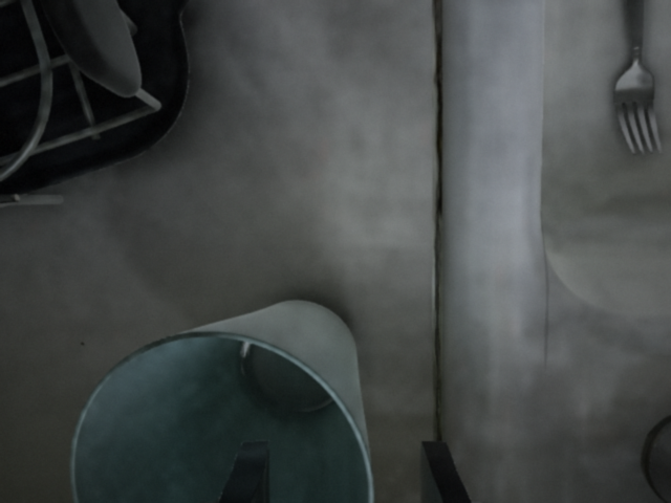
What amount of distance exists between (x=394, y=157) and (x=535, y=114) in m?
0.064

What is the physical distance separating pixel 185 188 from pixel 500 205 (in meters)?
0.151

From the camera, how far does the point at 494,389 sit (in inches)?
10.34

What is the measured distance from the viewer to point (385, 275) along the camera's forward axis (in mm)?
281

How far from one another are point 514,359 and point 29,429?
25.5 cm

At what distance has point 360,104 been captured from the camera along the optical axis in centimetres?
27.5

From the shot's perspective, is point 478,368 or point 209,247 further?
point 209,247

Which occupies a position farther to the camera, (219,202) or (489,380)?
(219,202)

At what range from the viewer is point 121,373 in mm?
173

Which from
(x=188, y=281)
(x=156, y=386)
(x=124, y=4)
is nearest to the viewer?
(x=156, y=386)

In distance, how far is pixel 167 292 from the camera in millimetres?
297

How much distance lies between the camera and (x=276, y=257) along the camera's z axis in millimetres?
287

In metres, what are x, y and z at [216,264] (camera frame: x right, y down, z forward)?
(-0.059, 0.007, 0.292)

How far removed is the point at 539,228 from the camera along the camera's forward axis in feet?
0.867

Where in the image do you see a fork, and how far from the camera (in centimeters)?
[630,83], 42.4 centimeters

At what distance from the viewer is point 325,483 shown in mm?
220

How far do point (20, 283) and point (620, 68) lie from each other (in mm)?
422

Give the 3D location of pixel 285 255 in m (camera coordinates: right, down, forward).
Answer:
(-0.024, 0.002, 0.287)
